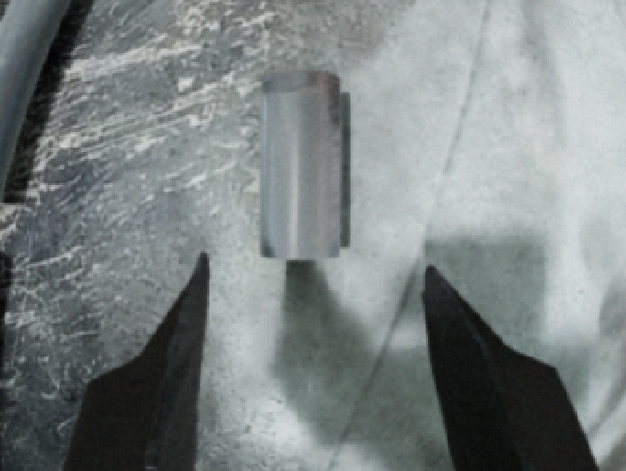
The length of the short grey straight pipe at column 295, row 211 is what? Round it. It's 5cm long.
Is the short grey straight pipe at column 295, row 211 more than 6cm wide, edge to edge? No.
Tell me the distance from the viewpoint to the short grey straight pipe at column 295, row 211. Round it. That's 11cm.
